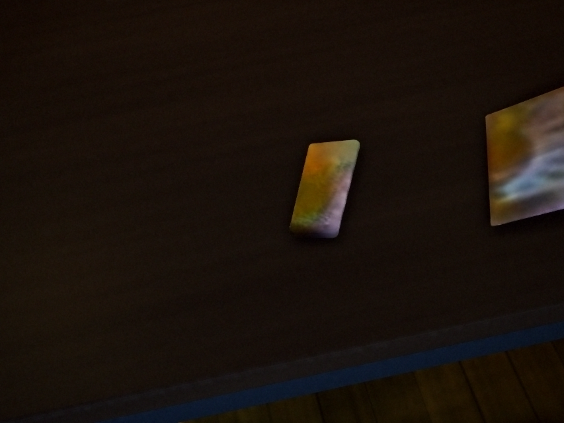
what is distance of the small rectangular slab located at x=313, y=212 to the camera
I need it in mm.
495 mm

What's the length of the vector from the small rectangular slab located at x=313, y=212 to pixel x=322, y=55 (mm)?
176 mm

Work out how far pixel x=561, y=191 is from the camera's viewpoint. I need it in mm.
494 mm

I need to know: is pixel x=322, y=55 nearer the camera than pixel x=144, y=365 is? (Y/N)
N

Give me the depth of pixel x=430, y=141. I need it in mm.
548 mm

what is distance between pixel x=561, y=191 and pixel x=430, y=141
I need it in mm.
100 mm

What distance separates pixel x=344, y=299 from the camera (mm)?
460 mm

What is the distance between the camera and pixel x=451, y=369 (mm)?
1248 mm

